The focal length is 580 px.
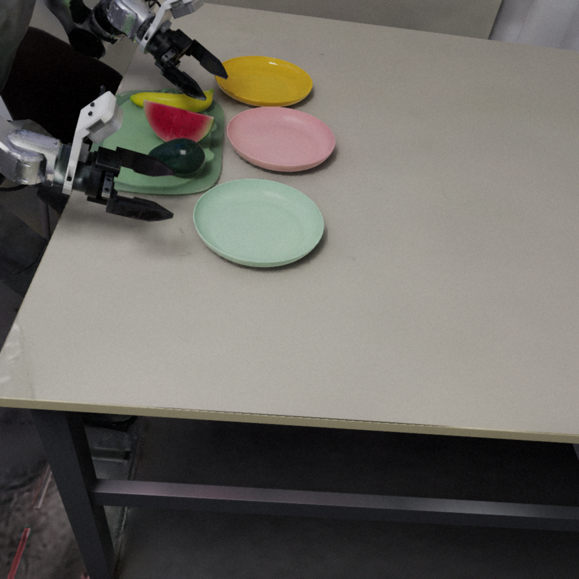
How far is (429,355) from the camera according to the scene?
741mm

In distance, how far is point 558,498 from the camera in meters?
1.47

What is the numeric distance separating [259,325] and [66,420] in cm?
27.9

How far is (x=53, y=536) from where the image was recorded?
4.128 ft

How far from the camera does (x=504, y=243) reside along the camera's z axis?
0.92 meters

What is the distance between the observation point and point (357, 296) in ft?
2.63

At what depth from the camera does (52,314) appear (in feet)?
2.34

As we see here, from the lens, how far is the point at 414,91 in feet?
4.14

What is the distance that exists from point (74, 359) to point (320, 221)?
398 mm

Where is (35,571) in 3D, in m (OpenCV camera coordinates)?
(-0.528, 0.586, 1.207)

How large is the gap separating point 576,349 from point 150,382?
1.829ft

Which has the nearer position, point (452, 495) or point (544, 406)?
point (544, 406)

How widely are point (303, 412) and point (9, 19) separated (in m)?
0.68

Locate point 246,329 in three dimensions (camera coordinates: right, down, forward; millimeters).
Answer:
(-55, 51, 734)

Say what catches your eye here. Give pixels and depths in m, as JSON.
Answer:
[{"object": "mint green plate", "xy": [258, 223], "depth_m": 0.877}, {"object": "pink plate", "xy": [252, 131], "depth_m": 1.058}, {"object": "red watermelon slice", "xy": [186, 122], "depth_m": 0.964}, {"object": "yellow plate", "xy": [282, 82], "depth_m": 1.204}]

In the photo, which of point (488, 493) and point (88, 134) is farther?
point (488, 493)

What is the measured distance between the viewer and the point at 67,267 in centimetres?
77.1

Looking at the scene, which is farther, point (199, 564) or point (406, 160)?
point (199, 564)
